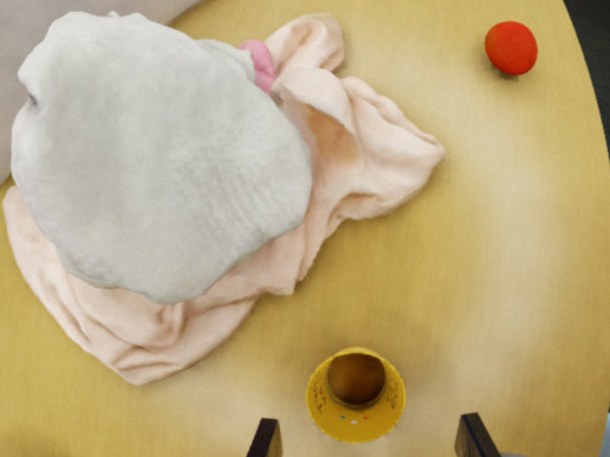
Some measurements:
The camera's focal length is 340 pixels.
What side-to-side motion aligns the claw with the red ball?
right by 0.120 m
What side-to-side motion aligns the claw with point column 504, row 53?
right by 0.112 m
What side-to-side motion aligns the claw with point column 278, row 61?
left by 0.059 m
